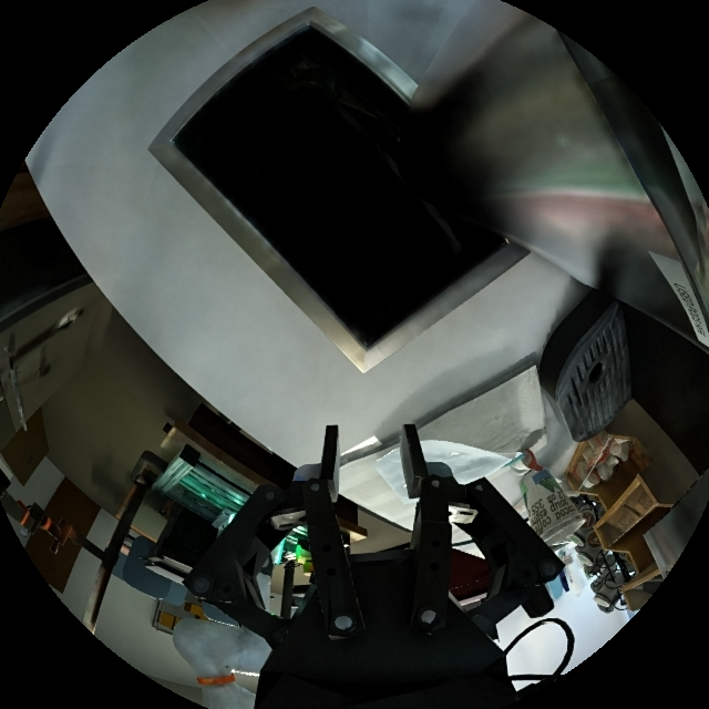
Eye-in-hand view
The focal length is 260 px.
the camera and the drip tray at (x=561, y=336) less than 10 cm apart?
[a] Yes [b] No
[b]
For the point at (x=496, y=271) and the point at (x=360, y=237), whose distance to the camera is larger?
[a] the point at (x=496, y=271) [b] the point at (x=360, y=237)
[b]
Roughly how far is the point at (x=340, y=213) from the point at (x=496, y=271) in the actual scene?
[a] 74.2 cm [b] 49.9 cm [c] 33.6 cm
[c]
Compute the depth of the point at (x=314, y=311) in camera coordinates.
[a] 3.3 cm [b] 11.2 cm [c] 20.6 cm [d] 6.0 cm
[c]
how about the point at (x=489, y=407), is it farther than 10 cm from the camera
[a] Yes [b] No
[a]
